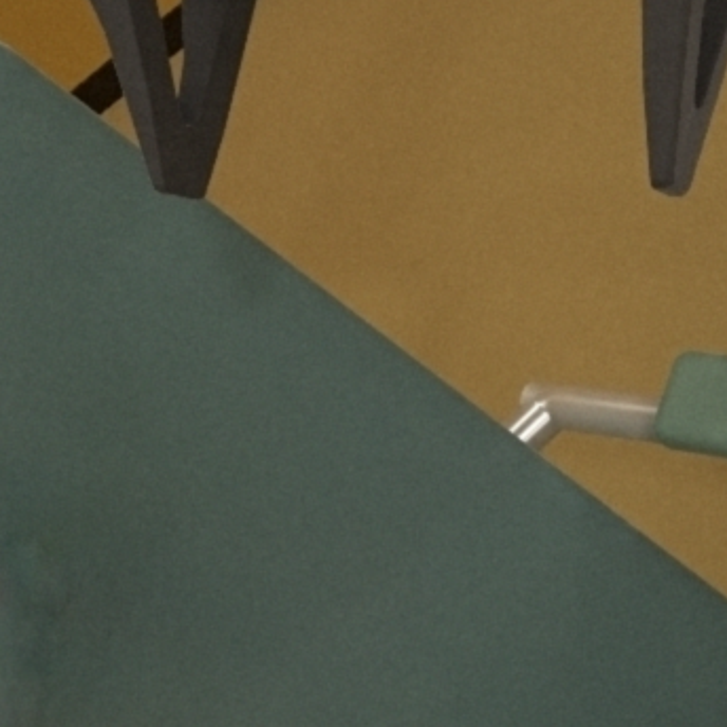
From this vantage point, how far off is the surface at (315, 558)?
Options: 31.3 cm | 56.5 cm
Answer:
56.5 cm
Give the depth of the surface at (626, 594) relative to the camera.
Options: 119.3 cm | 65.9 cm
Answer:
65.9 cm
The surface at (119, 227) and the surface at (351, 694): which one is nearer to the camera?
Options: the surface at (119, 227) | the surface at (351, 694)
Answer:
the surface at (119, 227)
